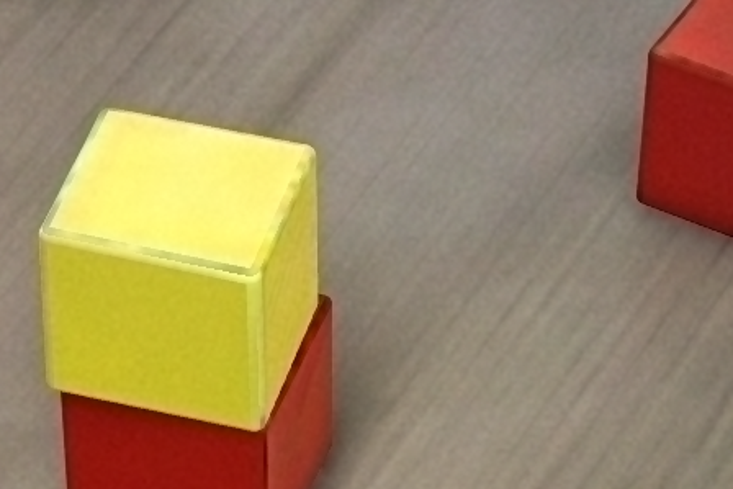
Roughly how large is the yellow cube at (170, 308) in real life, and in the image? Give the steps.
Real size ≈ 3.9 cm
Edges: (151, 410), (205, 126)
Size in the image = √((205 − 151)² + (410 − 126)²) = 289 px
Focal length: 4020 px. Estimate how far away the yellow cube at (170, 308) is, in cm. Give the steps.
Depth = focal length × real size / size in the image = 4020 × 3.9 / 289 = 54.2 cm
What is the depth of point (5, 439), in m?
0.59
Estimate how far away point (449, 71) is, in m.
0.64
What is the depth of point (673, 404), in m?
0.59
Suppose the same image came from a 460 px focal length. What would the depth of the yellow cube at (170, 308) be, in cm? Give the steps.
Depth = focal length × real size / size in the image = 460 × 3.9 / 289 = 6.2 cm
